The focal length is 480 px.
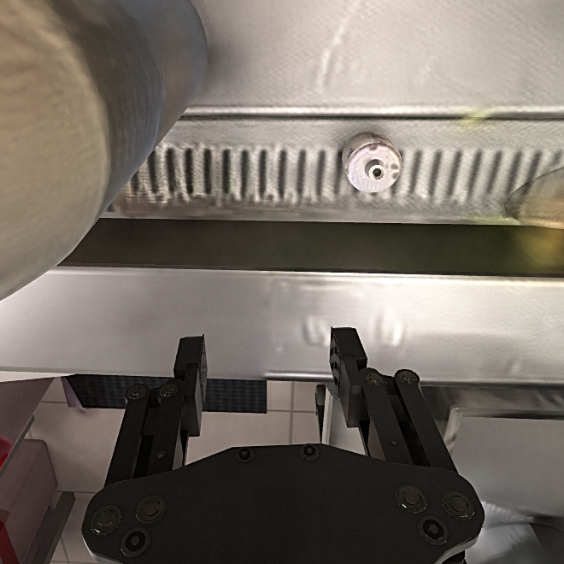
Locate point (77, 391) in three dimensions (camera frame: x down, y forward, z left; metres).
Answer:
(0.310, 1.375, 0.589)

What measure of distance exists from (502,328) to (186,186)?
0.21 metres

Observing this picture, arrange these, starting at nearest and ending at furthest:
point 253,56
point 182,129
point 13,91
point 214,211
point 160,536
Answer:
1. point 13,91
2. point 160,536
3. point 253,56
4. point 182,129
5. point 214,211

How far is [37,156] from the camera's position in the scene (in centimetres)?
8.5

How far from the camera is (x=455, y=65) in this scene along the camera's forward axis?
0.27 m

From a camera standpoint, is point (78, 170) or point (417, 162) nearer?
point (78, 170)

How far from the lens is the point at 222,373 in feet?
1.01

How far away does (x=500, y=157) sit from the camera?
0.30 m

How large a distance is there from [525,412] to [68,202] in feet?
1.06

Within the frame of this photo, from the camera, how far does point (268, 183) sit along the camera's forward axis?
0.31 m

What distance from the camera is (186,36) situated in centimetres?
20.3

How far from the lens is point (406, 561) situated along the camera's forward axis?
10.6 cm

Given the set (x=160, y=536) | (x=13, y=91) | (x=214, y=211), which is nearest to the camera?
(x=13, y=91)

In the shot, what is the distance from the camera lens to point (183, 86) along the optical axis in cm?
19.4

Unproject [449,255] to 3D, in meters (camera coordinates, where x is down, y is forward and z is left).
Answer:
(-0.017, 0.287, -0.097)

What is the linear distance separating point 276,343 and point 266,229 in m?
0.07

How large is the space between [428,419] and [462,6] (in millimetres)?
226

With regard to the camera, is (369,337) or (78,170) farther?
(369,337)

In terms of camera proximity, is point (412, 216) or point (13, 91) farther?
point (412, 216)

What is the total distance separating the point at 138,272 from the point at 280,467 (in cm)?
17.3

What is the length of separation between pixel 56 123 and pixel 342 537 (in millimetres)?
104

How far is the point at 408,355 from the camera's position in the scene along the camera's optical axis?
0.978 feet

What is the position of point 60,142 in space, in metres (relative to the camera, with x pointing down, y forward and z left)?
(-0.028, 0.090, 0.044)
